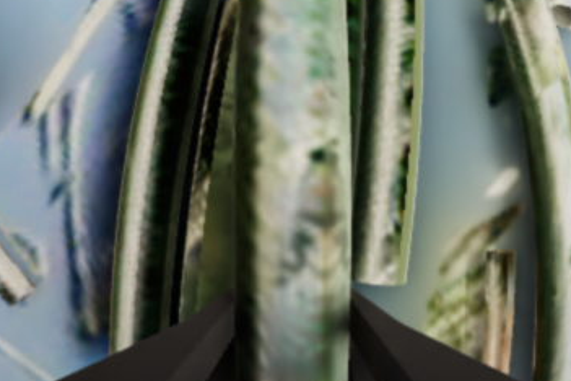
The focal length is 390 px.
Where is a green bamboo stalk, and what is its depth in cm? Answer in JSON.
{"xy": [303, 153], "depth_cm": 8.5}
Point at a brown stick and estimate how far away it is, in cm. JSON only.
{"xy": [498, 342], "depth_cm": 15.5}
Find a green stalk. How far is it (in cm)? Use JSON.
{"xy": [553, 287], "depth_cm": 14.6}
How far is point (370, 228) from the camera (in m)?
0.14
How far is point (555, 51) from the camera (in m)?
0.13
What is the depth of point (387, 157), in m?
0.14
